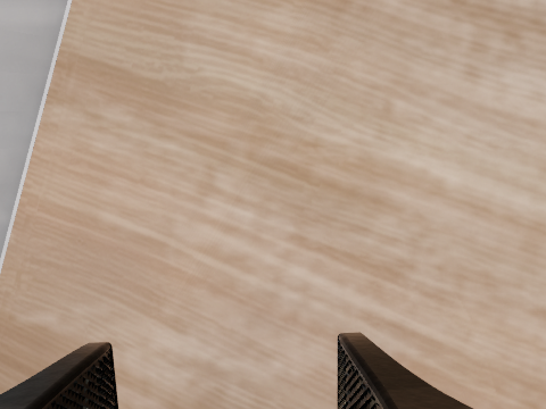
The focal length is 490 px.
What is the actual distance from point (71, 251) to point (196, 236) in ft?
0.245

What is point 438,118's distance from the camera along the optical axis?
214 millimetres

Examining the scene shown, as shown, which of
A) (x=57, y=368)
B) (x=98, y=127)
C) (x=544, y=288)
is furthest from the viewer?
(x=98, y=127)

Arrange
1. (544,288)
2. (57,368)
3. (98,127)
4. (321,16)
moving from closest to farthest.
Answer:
(57,368)
(544,288)
(321,16)
(98,127)

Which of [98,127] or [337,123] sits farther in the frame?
[98,127]

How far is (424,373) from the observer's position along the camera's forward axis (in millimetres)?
221

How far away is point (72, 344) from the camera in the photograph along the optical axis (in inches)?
10.74

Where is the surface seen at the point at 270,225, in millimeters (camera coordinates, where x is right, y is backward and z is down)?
(-1, -238, 10)

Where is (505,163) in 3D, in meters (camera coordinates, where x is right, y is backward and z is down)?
(0.099, -0.207, -0.018)

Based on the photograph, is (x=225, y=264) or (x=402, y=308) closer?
(x=402, y=308)

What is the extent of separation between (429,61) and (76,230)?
0.649ft

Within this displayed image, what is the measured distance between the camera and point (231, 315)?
9.68 inches

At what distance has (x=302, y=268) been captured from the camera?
23.5 cm

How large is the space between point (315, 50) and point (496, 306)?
0.139 m

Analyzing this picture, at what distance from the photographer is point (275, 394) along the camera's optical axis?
0.792 feet

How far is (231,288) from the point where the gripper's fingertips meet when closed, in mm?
127

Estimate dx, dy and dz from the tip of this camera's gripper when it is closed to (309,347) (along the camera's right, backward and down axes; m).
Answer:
(0.028, -0.117, 0.028)

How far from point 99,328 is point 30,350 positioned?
0.158 feet

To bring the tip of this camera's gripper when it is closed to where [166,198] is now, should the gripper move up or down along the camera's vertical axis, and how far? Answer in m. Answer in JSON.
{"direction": "up", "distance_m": 0.043}

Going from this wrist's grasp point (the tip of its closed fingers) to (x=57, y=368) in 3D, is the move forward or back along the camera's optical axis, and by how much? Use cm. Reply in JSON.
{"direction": "back", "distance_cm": 2.1}

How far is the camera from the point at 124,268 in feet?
0.858

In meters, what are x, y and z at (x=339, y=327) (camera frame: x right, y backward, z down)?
(0.031, -0.231, 0.058)

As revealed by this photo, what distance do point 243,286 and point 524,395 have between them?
134 mm

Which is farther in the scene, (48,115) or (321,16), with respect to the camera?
(48,115)

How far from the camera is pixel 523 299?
20.8cm

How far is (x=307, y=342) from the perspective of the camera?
0.773 feet

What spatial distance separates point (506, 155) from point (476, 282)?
56mm
